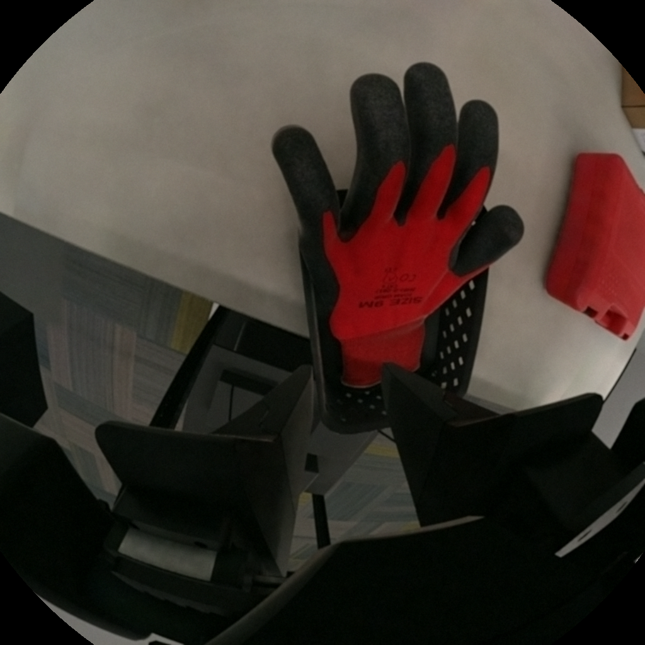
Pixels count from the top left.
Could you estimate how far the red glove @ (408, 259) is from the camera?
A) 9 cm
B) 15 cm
B
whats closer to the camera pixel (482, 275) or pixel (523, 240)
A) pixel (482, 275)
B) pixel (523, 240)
A
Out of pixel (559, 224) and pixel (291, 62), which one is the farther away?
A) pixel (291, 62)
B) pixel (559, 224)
B
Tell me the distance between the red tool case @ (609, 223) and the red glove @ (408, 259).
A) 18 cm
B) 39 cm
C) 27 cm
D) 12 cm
C
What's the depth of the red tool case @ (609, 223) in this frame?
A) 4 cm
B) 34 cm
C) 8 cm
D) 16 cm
D
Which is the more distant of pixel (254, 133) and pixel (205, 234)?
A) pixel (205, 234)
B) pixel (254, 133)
A
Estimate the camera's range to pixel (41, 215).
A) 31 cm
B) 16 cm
B
